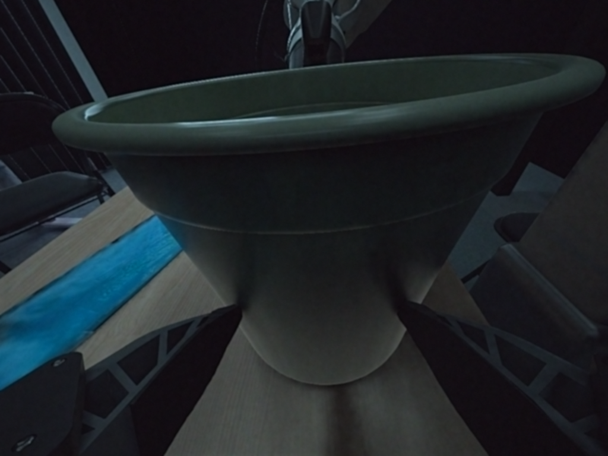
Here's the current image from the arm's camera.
Query: Depth-wise, the green waste bin at 300,171 or the spot at 593,332: which comes first?
Result: Weighing the green waste bin at 300,171 against the spot at 593,332 for camera distance, the nearer is the green waste bin at 300,171.
Query: How far away does the spot at 338,34 sit from the point where this was shot? Report lengths in mm.
Result: Looking through the camera, the spot at 338,34 is about 283 millimeters away.
Query: Please report the distance between the lens and the spot at 312,28. Report lengths in mm.
Result: The estimated depth of the spot at 312,28 from the camera is 213 millimeters.
Query: Need depth of the spot at 493,87 from the camera. Report lengths in mm.
Result: The distance from the camera to the spot at 493,87 is 120 millimeters.
Query: What distance separates the spot at 247,345 from the camera? Report lengths in mm.
Result: From where the picture was taken, the spot at 247,345 is about 217 millimeters away.
Query: Is the spot at 158,96 in excess of 62 millimeters from the lens?
Result: yes
Query: What's the as-the-crow-flies distance from the spot at 493,87 to the green waste bin at 300,171? Report lengths in mm.
Result: distance from the spot at 493,87 to the green waste bin at 300,171 is roughly 139 millimeters
